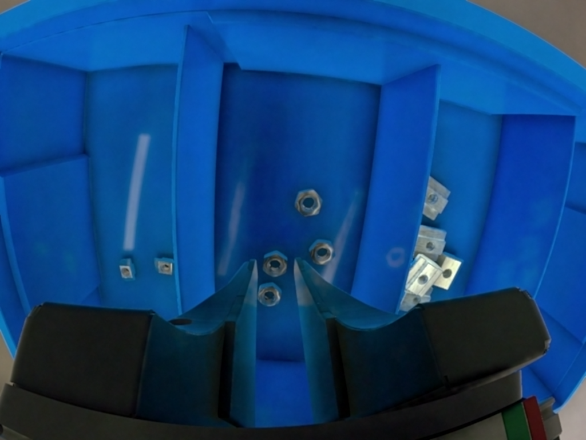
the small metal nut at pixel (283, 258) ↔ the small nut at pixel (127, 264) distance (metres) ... 0.092
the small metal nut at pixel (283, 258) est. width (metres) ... 0.013
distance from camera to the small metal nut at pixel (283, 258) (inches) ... 6.0
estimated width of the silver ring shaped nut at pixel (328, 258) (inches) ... 0.5
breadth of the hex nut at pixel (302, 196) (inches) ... 0.6
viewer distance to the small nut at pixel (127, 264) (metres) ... 0.152
